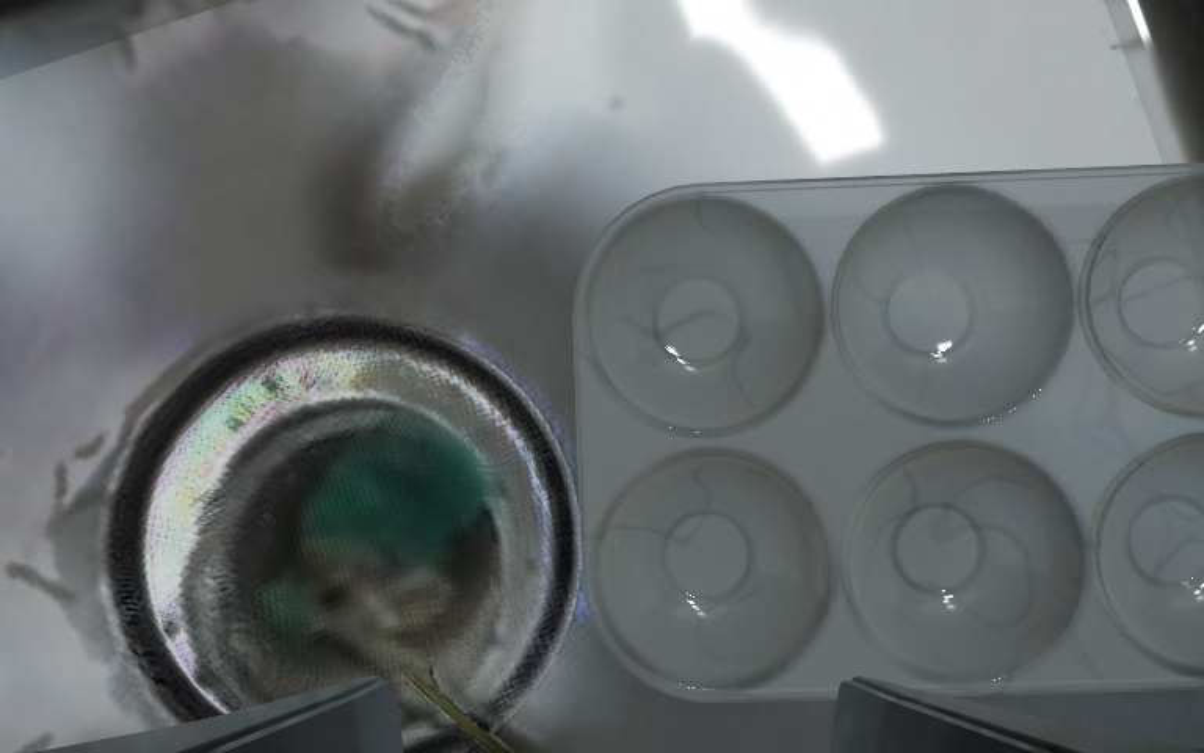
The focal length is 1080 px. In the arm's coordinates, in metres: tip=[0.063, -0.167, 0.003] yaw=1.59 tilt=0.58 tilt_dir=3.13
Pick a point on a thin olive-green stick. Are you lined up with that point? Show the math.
Thin olive-green stick: pixel (450, 709)
Where the gripper would land: (598, 567)
Error right in the image ≈ -0.032 m
Error up in the image ≈ -0.033 m
Image right, in the arm's axes = (cos(yaw), sin(yaw)) = (cos(1.59), sin(1.59)) = (-0.019, 1.000)
Image up, in the arm's axes = (-sin(yaw), cos(yaw)) = (-1.000, -0.019)
Move = error right * image right + error up * image up = -0.032 * (-0.019, 1.000) + (-0.033) * (-1.000, -0.019) = (0.034, -0.031) m
Goal = tip + move = (0.063, -0.167) + (0.034, -0.031) = (0.097, -0.198) m
Length of the move = sqrt(0.034^2 + (-0.031)^2) = 0.046 m
Lined up (within 0.02 m)? 0.046 >= 0.02, so no
